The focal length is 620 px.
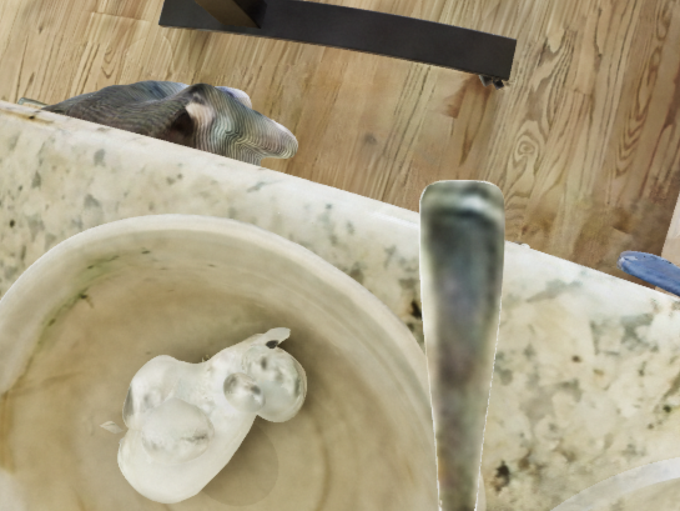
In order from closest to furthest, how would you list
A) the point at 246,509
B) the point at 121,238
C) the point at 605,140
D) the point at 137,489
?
the point at 121,238, the point at 137,489, the point at 246,509, the point at 605,140

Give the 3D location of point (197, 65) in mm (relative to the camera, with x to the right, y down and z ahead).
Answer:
(-291, -380, 1196)

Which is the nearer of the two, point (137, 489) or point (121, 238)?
point (121, 238)

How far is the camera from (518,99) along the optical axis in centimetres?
110.4

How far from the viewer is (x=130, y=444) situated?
8.70 inches

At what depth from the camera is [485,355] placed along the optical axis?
13.2 centimetres

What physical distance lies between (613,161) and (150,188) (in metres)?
1.024

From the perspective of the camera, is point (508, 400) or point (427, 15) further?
point (427, 15)

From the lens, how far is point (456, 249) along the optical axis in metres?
0.129

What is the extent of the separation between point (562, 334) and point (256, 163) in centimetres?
41.4

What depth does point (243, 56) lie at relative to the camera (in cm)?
118.1

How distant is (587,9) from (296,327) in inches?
42.88

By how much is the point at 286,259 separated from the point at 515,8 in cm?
108.0

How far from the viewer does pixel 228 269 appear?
0.679ft

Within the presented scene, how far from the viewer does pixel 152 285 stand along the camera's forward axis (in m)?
0.227

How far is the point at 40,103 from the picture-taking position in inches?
24.49

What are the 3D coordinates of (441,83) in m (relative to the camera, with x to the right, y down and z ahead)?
(0.183, -0.324, 1.125)
